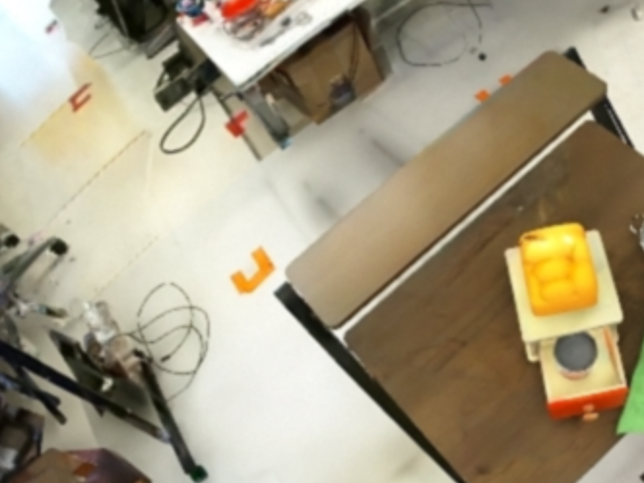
The point at [258, 278] closer than 3.6 meters to the lens? Write 1 for yes and 0 for no. 1
From the camera's point of view, is the point at [299, 414] or the point at [468, 462] farther away? In terms of distance to the camera, between the point at [468, 462] and the point at [299, 414] the larger belongs to the point at [299, 414].
What's the distance to the point at [181, 472] from the camera position? Roughly is fine. Looking through the camera, the point at [181, 472] is about 1.8 meters away.
Please estimate how far the point at [299, 414] lies from the point at [251, 158]. Roughly is fine. The segment joining the point at [299, 414] and the point at [251, 158] has a length of 1.0 meters.
The point at [136, 388] is how far from the point at [258, 278]? Roughly is fine. The point at [258, 278] and the point at [136, 388] are 0.6 meters apart.
farther from camera: the point at [251, 158] than the point at [136, 388]? Write 1 for yes and 0 for no. 1
